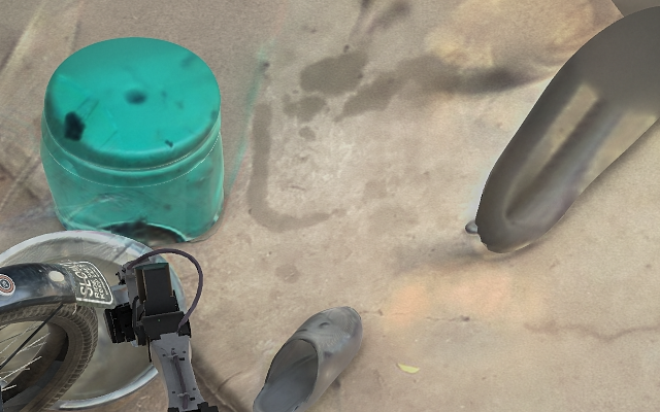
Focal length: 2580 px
how far away is the surface at (177, 371) from the camera in this shot
a. 8.0 m
b. 4.0 m
c. 1.0 m
d. 2.0 m
b
Is the black bicycle at (62, 305) or is the surface at (120, 238) the farther one from the camera?
a. the surface at (120, 238)
b. the black bicycle at (62, 305)
a
What's the depth to the grey sandal at (294, 390)?
a. 7.6 m
b. 4.4 m
c. 13.0 m
d. 2.6 m
b
Please give distance of the grey sandal at (294, 390) from the black bicycle at (62, 305).
a. 0.4 m
b. 0.7 m
c. 0.2 m
b
Any idea how far the surface at (61, 245) is from the surface at (177, 371)?
a. 1.2 m
b. 0.6 m
b
